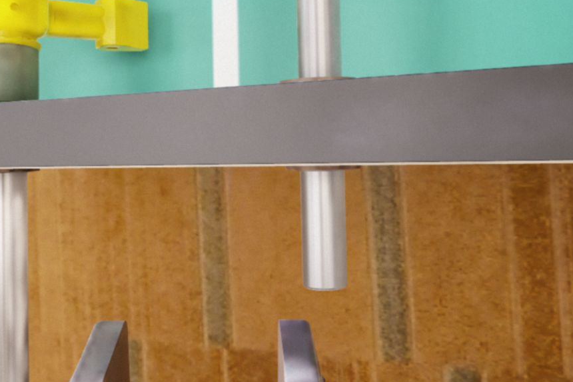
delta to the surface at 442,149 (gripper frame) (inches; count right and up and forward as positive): [2.5, 1.6, 1.5]
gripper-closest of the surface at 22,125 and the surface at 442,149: surface at 442,149
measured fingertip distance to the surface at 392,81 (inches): 3.6
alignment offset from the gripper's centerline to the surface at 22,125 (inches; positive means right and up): [-2.9, 1.5]
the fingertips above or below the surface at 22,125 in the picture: below
